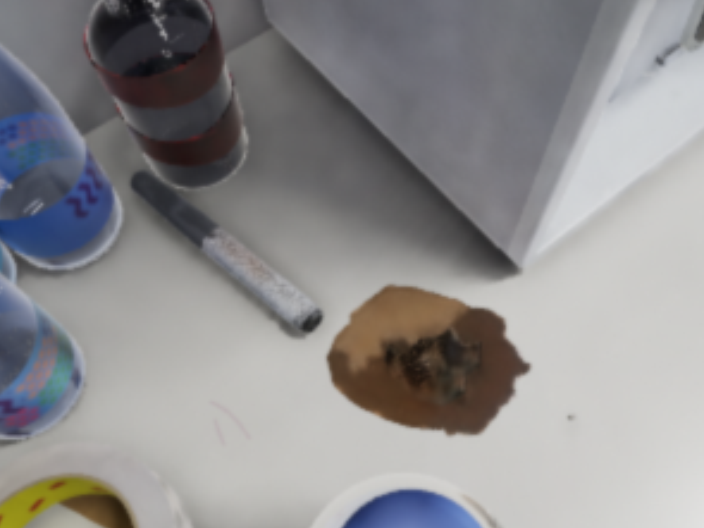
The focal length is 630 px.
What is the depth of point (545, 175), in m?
0.266
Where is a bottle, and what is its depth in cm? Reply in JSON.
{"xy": [182, 120], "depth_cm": 31.9}
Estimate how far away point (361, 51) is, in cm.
33.0
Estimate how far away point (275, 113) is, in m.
0.398
